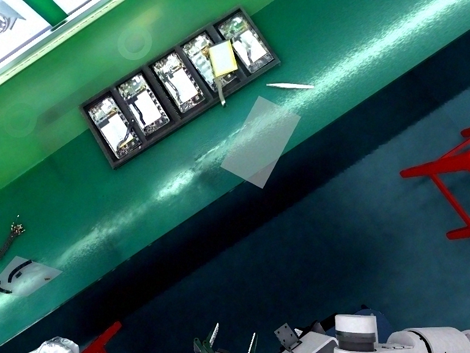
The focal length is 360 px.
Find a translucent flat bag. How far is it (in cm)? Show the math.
Location: (18, 273)
Edge pixels: (24, 296), (34, 261)
Span in the image = √((34 - 24)² + (296 - 261)²) = 36 px
Real span ≈ 8.9 cm
Depth = focal length · real span / span in the image = 360 · 8.9 / 36 = 89.0 cm
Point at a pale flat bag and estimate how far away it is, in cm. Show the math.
Location: (253, 157)
Edge pixels: (241, 177), (279, 106)
Span in the image = √((279 - 241)² + (177 - 106)²) = 81 px
Real span ≈ 20.6 cm
Depth = focal length · real span / span in the image = 360 · 20.6 / 81 = 91.6 cm
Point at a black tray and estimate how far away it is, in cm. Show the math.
Location: (147, 143)
Edge pixels: (158, 54), (198, 117)
Span in the image = √((198 - 158)² + (117 - 54)²) = 75 px
Real span ≈ 20.2 cm
Depth = focal length · real span / span in the image = 360 · 20.2 / 75 = 97.0 cm
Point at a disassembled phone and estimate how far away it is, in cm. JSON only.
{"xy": [198, 54], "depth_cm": 93.9}
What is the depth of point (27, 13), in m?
0.892
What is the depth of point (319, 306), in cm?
153.8
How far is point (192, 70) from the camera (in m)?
0.926
